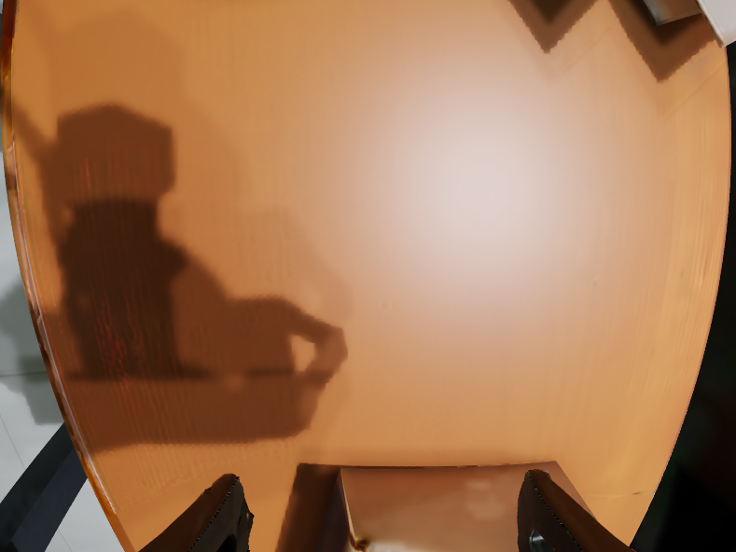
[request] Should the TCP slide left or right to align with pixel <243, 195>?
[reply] It's left for pixel <243, 195>.
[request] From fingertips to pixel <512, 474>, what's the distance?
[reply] The gap is 5.4 inches.
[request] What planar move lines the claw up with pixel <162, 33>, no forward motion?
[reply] Jog 3.4 inches left and 4.6 inches up.
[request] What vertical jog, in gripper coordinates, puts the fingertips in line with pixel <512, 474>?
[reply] The gripper should go 3.4 inches down.
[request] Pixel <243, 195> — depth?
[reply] I'd estimate 6.1 inches.
